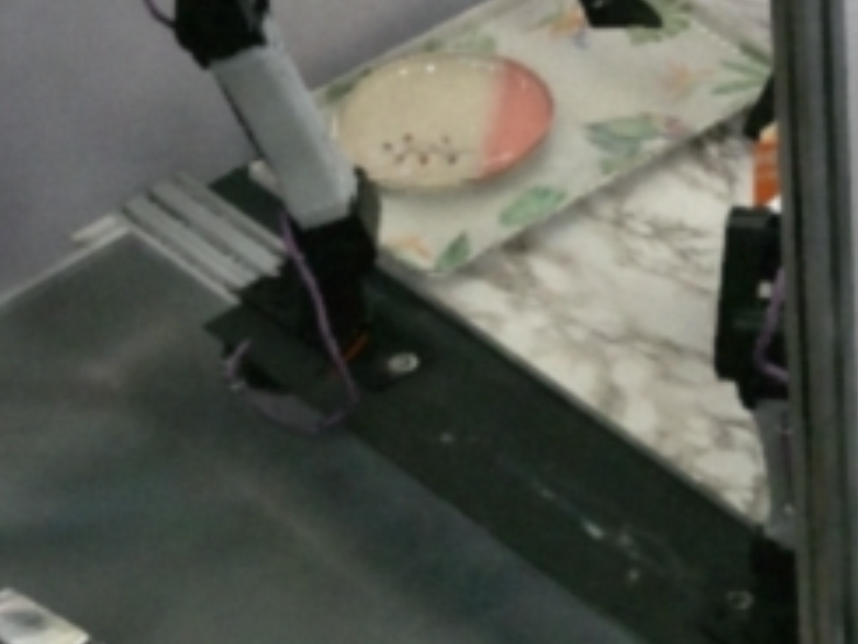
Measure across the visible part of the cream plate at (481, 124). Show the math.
Actual size ≈ 21.0 cm
Edges: (332, 120), (553, 120)
Size in pixels = 553 - 332 = 221 px
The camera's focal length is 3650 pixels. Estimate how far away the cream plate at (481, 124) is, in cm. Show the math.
Depth = focal length * actual size / size in pixels = 3650 * 21.0 / 221 = 346.8 cm
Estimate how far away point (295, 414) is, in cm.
315.7
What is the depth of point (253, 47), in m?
3.023
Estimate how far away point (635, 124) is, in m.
3.458
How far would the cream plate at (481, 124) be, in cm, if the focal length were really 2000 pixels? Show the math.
Depth = focal length * actual size / size in pixels = 2000 * 21.0 / 221 = 190.0 cm
